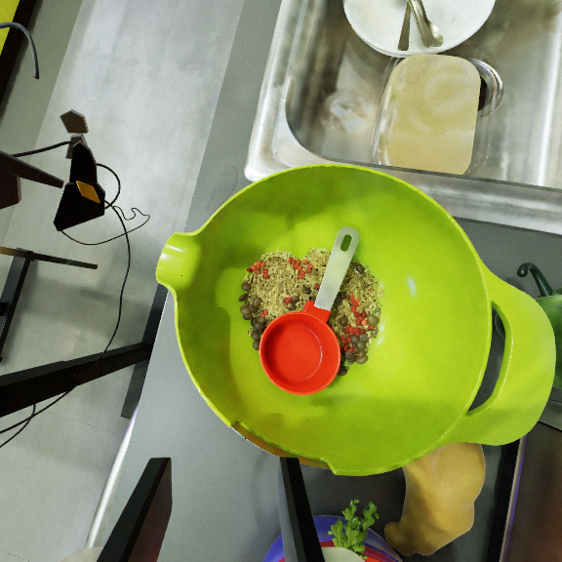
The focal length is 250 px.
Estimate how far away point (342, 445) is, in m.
0.160
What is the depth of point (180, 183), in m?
1.201
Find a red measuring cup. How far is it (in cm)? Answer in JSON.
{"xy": [304, 364], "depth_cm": 21.3}
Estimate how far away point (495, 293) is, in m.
0.142
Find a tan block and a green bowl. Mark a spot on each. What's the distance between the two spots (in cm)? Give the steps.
Tan block: at (417, 113), depth ≈ 34.6 cm
Green bowl: at (444, 331), depth ≈ 17.3 cm
Difference across the image ≈ 28.4 cm
Depth difference = 34.6 − 17.3 = 17.3 cm
Straight-line distance = √(difference across the image² + depth difference²) = √(28.4² + 17.3²) = 33.3 cm
